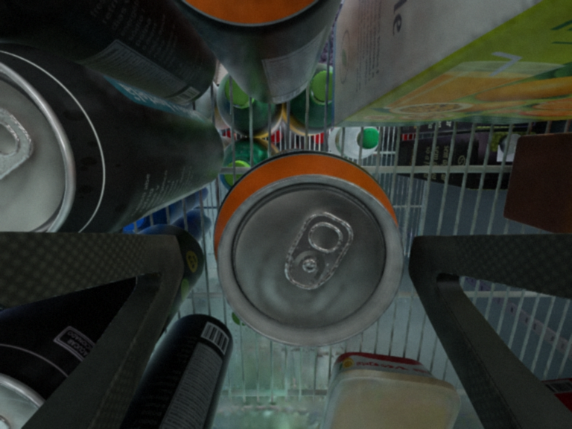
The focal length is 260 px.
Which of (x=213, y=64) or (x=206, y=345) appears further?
(x=206, y=345)

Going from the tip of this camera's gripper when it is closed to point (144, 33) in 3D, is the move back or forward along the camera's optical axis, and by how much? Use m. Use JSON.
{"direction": "forward", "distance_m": 0.022}

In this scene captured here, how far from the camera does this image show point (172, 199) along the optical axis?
0.14 m

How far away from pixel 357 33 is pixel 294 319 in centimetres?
13.6

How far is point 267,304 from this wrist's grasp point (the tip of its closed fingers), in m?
0.02

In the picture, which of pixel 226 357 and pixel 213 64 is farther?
pixel 226 357

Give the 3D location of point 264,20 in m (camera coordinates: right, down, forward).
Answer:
(-0.006, -0.054, 0.072)

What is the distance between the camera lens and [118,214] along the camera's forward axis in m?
0.09

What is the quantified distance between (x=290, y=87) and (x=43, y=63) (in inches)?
4.51

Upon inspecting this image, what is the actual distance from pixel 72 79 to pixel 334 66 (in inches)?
6.60

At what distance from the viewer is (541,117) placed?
163mm

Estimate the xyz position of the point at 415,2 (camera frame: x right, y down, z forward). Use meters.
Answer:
(0.036, -0.058, 0.072)

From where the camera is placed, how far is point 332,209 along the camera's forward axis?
0.07 metres

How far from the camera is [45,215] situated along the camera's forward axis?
0.07 m

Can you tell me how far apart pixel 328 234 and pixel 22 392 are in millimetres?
113

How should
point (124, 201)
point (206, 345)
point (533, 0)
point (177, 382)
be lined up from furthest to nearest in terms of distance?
point (206, 345), point (177, 382), point (124, 201), point (533, 0)

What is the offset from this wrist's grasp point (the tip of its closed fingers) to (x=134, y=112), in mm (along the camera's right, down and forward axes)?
(-57, -50, 8)

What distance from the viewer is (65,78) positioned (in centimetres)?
7.4

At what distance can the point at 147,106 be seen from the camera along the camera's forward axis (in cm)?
10.6

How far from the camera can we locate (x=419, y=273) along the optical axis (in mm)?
78

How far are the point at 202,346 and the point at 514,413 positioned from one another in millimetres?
211

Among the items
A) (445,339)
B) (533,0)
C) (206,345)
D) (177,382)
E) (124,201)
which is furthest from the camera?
(206,345)

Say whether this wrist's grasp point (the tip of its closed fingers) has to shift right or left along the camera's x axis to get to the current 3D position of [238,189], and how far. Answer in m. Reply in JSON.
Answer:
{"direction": "left", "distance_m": 0.018}

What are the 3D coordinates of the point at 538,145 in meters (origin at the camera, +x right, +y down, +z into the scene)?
(0.191, -0.052, 0.197)

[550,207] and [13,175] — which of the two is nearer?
[13,175]

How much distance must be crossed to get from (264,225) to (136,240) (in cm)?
3.2

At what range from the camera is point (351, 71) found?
143 millimetres
